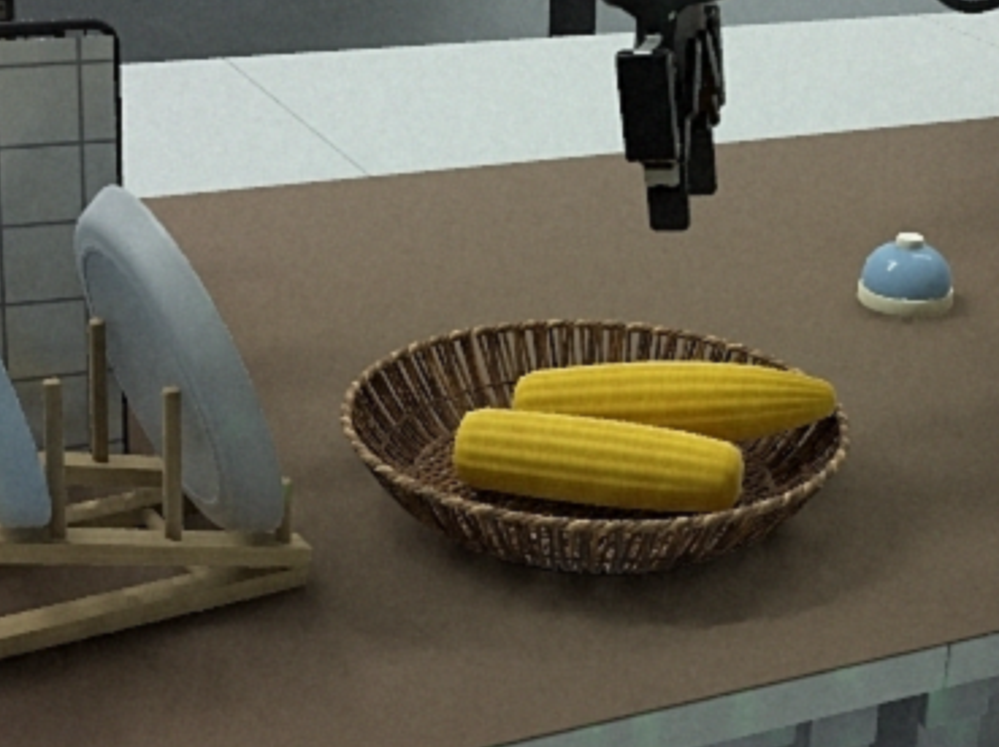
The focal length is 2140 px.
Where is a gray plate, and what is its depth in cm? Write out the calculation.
Pixel: (236, 466)
Opposite edges: (95, 199), (261, 532)
Span in the image = √((261 - 95)² + (532 - 199)²) = 372 px
Physical span ≈ 17.8 cm
Depth = focal length × physical span / span in the image = 2140 × 17.8 / 372 = 102.4 cm
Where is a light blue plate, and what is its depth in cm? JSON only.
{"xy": [9, 464], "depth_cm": 92.2}
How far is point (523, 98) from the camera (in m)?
1.97
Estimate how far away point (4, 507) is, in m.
0.95
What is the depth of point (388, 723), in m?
0.95
